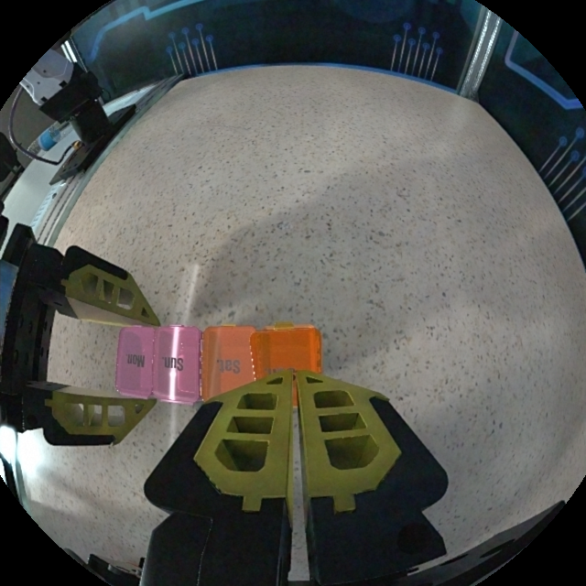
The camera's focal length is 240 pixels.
From where the picture was taken, the surface at <241, 179> is about 19 cm away.
Of the surface at <348, 160> and the surface at <259, 288>, the more remote from the camera is the surface at <348, 160>.
For the surface at <74, 429> versus the surface at <349, 138>, the deeper object is the surface at <349, 138>.
